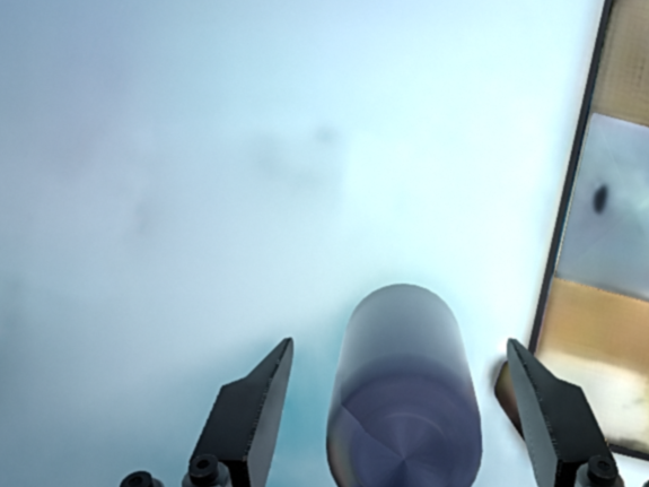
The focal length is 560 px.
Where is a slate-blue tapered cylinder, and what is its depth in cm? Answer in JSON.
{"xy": [392, 340], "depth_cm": 14.2}
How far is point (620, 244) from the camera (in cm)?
21.7
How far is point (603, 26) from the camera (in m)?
0.226
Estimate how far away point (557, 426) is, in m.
0.137
